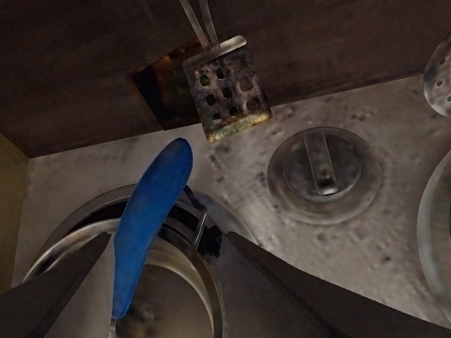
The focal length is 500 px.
sideways move needed to align with the stove knob? Report lengths in cm. Tell me briefly.
Answer: 7.6 cm to the right or so.
tcp to the blue handled utensil at (132, 251) along the approach axis, how far
Report lengths in cm. Tell me briefly.
Answer: About 5.3 cm, forward only.
whats the distance to the metal slotted spatula from the gripper fingers
Report lengths in cm. Tell me briefly.
Answer: 9.6 cm away.
How far apart sideways are the gripper tips and the spot at pixel (368, 239), and in what direction? Report lengths in cm. Tell me briefly.
Answer: Looks like 9.7 cm to the right.
Does aligning the hand with the blue handled utensil at (132, 251) involve moving right?
Answer: No
Is the spot at pixel (277, 227) further left than the gripper is?
Answer: No
